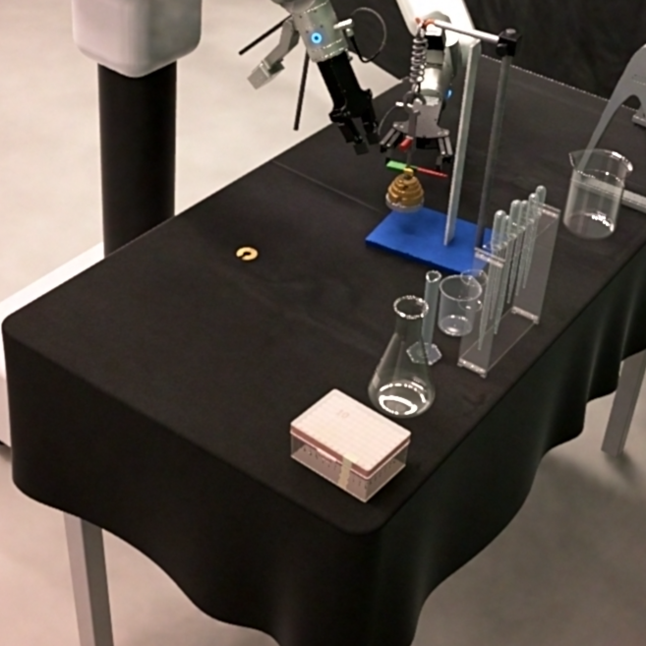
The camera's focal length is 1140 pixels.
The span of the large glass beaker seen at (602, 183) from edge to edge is eight centimetres.
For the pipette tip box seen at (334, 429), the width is thirteen centimetres.
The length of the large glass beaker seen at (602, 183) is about fourteen centimetres.
